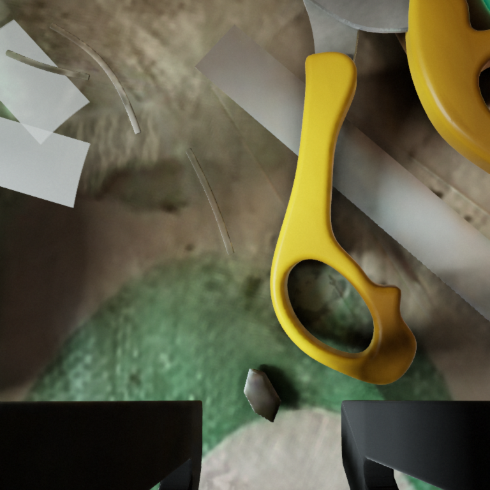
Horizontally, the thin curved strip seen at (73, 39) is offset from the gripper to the left.
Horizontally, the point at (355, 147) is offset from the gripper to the right.
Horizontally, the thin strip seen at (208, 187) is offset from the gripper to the left.
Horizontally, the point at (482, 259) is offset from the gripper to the right.
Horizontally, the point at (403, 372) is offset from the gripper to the right.
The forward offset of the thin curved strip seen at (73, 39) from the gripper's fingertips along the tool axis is 2.9 centimetres.
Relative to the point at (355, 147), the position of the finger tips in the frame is lower.
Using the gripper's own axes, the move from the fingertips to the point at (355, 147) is 3.1 centimetres to the right, 7.8 centimetres up and 2.9 centimetres forward.
